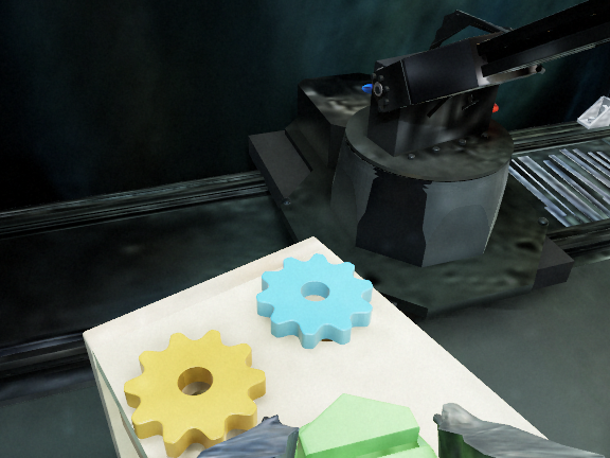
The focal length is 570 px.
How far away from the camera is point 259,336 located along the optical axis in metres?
0.25

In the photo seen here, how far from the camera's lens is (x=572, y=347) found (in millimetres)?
420

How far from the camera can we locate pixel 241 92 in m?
0.58

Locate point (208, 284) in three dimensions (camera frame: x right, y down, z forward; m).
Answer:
(-0.047, 0.027, 0.275)

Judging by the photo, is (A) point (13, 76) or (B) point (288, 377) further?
(A) point (13, 76)

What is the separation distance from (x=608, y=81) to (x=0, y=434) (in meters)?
0.68

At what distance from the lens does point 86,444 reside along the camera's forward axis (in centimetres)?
34.6

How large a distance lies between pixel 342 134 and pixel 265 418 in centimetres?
41.1

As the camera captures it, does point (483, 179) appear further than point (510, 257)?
No

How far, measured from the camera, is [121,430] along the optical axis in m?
0.28

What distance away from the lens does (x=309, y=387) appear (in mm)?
229

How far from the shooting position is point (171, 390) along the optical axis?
21.4cm

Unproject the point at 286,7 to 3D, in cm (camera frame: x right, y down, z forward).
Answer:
(-1.8, -20.9, 54.3)

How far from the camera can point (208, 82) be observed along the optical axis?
1.797 ft

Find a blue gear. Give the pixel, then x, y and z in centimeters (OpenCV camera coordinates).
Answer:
(292, 289), at (-0.6, 2.8, 26.0)

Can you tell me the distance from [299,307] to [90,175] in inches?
15.09

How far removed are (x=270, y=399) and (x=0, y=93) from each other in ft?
1.24
